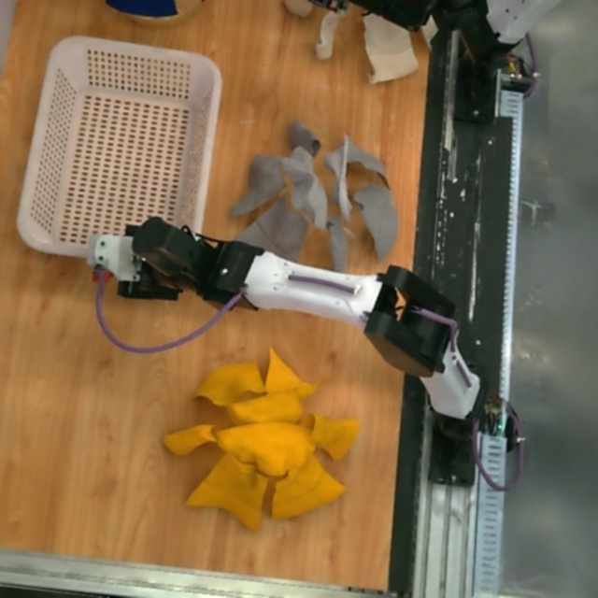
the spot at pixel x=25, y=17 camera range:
1.7 m
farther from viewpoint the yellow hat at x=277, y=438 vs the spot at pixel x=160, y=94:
the spot at pixel x=160, y=94
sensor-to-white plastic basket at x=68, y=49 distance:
1.6 m
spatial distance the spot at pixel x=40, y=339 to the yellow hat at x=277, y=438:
0.4 m
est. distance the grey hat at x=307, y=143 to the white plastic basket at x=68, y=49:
0.4 m
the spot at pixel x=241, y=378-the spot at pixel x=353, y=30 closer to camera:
the spot at pixel x=241, y=378
